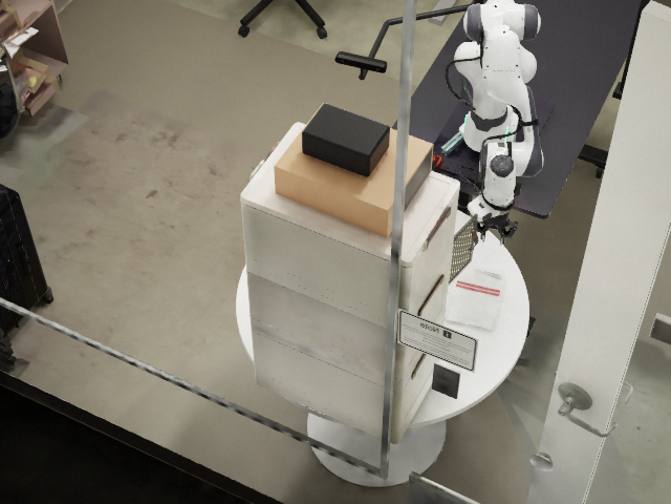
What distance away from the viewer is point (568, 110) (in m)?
4.324

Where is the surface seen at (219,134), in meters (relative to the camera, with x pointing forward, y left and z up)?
(5.390, 0.503, 0.507)

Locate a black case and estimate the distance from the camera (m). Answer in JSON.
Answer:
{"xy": [343, 131], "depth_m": 2.947}

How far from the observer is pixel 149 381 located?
4571 millimetres

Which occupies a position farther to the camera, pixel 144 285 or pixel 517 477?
pixel 144 285

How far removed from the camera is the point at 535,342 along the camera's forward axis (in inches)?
184.04

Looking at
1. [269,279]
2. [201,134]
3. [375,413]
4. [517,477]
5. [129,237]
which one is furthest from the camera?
[201,134]

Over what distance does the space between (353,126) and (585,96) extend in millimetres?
1662

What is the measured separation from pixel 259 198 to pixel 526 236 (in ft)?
7.188

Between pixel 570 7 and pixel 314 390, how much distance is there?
198.3cm

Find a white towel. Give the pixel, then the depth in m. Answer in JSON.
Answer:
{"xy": [471, 301], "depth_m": 3.862}

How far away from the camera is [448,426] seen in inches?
174.85

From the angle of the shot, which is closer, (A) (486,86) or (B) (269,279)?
(B) (269,279)

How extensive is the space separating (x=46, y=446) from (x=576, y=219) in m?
2.266

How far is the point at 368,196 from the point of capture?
9.565 feet

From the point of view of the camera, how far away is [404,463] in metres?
4.334

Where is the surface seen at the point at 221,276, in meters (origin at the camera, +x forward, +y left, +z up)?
(4.886, 0.447, -0.097)

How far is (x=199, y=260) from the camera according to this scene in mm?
4938

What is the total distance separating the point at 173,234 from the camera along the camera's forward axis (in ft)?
16.491
